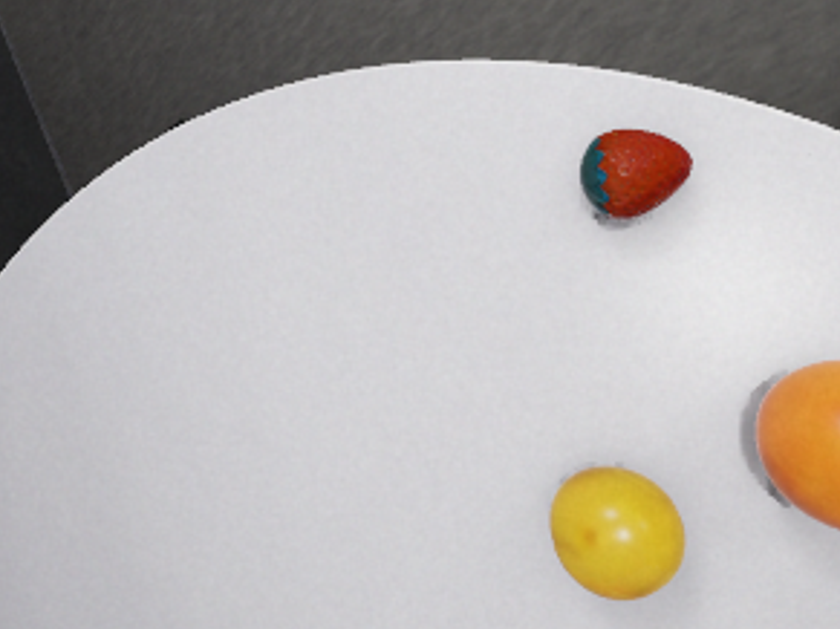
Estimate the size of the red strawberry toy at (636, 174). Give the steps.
Real size ≈ 4.2 cm
Edges: (636, 130), (636, 218)
Apparent size = 218 - 130 = 88 px
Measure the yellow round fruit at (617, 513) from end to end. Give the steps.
Real size ≈ 5.8 cm
Edges: (617, 467), (617, 599)
Apparent size = 599 - 467 = 132 px
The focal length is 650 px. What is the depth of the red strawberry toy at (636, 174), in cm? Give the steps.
Distance = focal length · real size / apparent size = 650 · 4.2 / 88 = 31.0 cm
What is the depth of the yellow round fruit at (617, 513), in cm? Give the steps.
Distance = focal length · real size / apparent size = 650 · 5.8 / 132 = 28.6 cm
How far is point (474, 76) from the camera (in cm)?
38.4
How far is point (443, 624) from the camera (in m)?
0.376
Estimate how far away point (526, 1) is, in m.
1.109
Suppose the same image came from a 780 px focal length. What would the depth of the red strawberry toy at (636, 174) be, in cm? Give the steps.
Distance = focal length · real size / apparent size = 780 · 4.2 / 88 = 37.2 cm
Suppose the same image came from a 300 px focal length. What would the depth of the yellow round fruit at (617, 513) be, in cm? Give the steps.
Distance = focal length · real size / apparent size = 300 · 5.8 / 132 = 13.2 cm
